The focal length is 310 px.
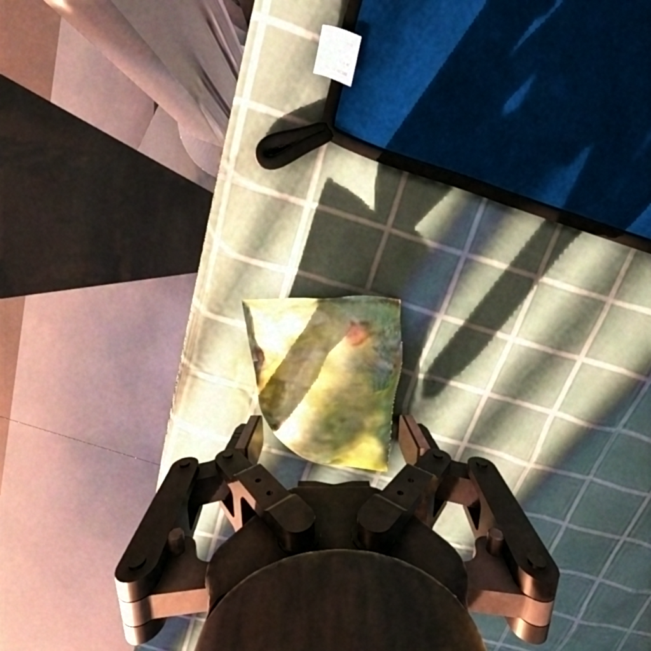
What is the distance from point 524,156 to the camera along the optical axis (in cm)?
16.6

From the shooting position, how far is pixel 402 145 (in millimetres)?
164

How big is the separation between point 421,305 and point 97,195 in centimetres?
29.0

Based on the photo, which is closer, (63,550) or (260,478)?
(260,478)

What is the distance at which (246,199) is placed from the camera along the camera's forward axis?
174 mm

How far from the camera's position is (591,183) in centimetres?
16.9

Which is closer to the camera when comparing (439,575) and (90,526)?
(439,575)

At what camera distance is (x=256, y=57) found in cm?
16.0

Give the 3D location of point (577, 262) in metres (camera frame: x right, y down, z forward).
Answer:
(0.148, -0.037, 0.184)

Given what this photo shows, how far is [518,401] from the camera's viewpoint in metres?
0.202

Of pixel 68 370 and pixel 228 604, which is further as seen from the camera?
pixel 68 370

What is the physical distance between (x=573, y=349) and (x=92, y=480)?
1.282 meters

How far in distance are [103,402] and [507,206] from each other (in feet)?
3.642

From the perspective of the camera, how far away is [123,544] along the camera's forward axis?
1039 mm

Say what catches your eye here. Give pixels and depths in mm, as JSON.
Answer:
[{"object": "yellow green packet", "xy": [325, 352], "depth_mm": 171}]

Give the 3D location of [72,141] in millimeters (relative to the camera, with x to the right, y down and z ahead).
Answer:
(-187, -136, 230)

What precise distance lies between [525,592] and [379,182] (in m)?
0.181

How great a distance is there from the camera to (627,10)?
15.2cm
